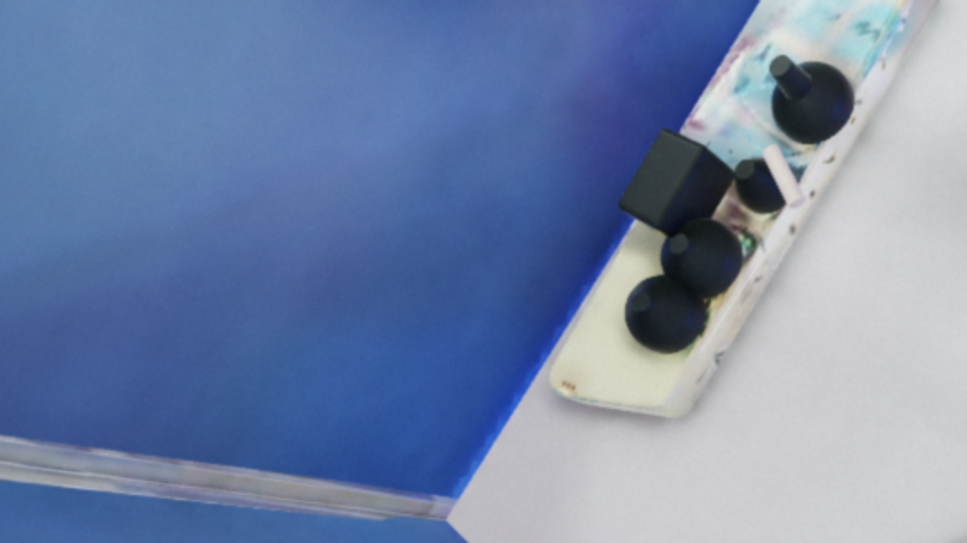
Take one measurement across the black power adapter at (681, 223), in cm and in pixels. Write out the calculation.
Actual size ~ 7.1 cm
Edge pixels: (630, 182), (740, 270)
Size in the image = sqrt((740 - 630)**2 + (270 - 182)**2) = 141 px
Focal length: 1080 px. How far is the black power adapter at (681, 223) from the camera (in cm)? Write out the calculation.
Distance = focal length * actual size / size in the image = 1080 * 7.1 / 141 = 54.4 cm
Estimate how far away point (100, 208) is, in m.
0.424
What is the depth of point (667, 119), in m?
0.634
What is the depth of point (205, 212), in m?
0.457
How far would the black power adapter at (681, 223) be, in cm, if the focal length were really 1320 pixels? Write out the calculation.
Distance = focal length * actual size / size in the image = 1320 * 7.1 / 141 = 66.5 cm
